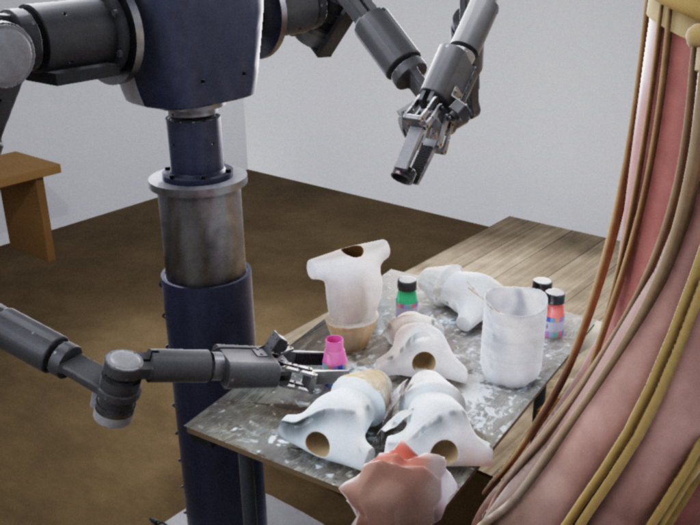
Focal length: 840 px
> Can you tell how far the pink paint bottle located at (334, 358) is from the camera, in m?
Roughly 1.31 m.
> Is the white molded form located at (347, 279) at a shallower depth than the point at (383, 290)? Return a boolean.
true
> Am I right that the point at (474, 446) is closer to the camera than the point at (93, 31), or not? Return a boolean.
true
